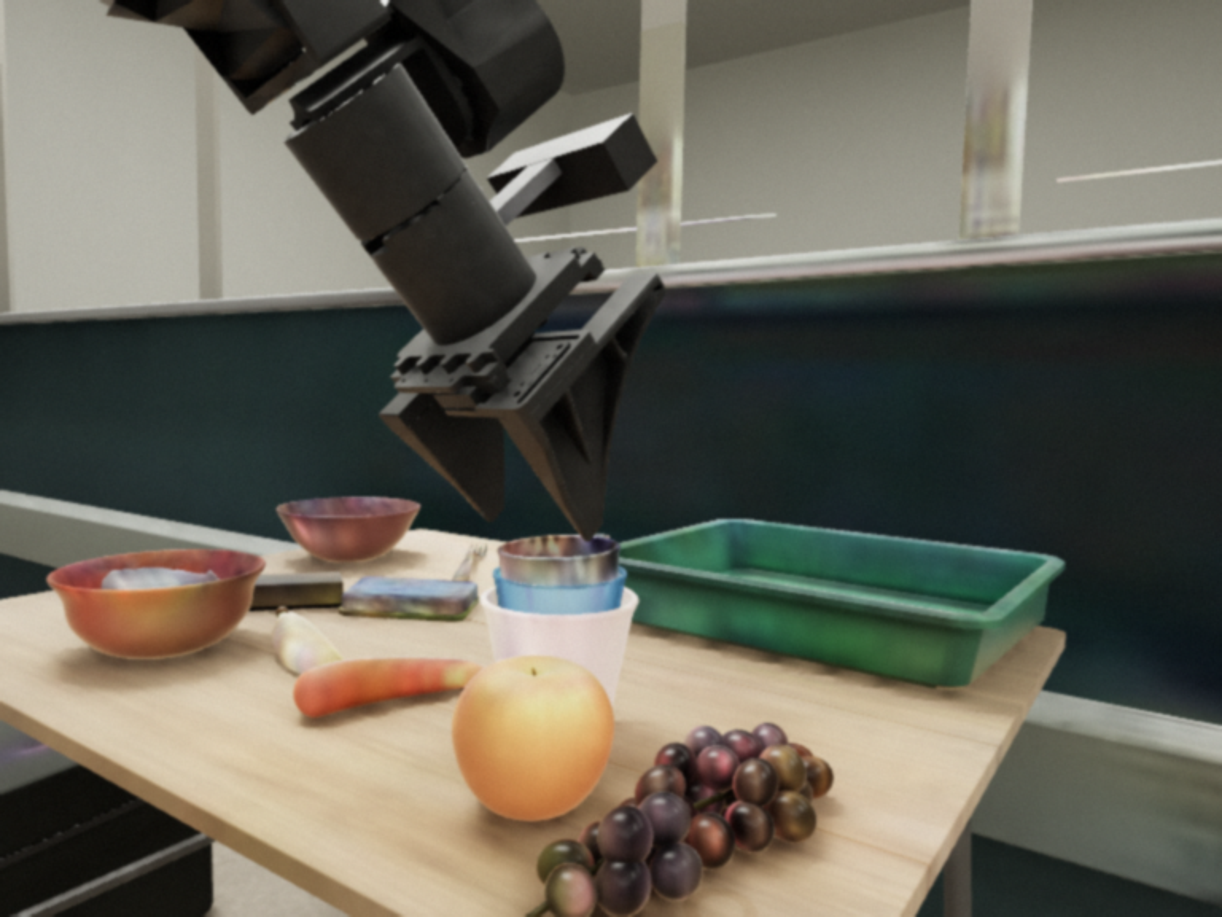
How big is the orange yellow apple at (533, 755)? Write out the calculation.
True size: about 7.7 cm
Edges: (533, 654), (533, 821)
Size in the image = 821 - 654 = 167 px
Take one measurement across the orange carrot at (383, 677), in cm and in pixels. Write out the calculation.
True size: about 11.4 cm
Edges: (292, 696), (468, 660)
Size in the image = sqrt((468 - 292)^2 + (696 - 660)^2) = 180 px
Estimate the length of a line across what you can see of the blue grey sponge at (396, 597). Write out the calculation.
True size: about 12.0 cm
Edges: (342, 595), (478, 602)
Size in the image = sqrt((478 - 342)^2 + (602 - 595)^2) = 136 px
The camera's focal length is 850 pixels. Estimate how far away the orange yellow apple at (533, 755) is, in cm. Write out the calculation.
Depth = focal length * true size / size in the image = 850 * 7.7 / 167 = 39.2 cm
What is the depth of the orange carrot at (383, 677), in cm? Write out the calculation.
Depth = focal length * true size / size in the image = 850 * 11.4 / 180 = 53.8 cm
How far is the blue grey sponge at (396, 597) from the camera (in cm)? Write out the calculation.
Depth = focal length * true size / size in the image = 850 * 12.0 / 136 = 75.0 cm
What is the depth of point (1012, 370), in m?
0.884
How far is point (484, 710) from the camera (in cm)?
38.7
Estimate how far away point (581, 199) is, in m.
0.416
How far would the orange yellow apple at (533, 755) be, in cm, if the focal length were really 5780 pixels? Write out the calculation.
Depth = focal length * true size / size in the image = 5780 * 7.7 / 167 = 266.5 cm
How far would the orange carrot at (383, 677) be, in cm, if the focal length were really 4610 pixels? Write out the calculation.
Depth = focal length * true size / size in the image = 4610 * 11.4 / 180 = 292.0 cm
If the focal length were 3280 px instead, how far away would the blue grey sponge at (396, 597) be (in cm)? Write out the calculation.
Depth = focal length * true size / size in the image = 3280 * 12.0 / 136 = 289.4 cm
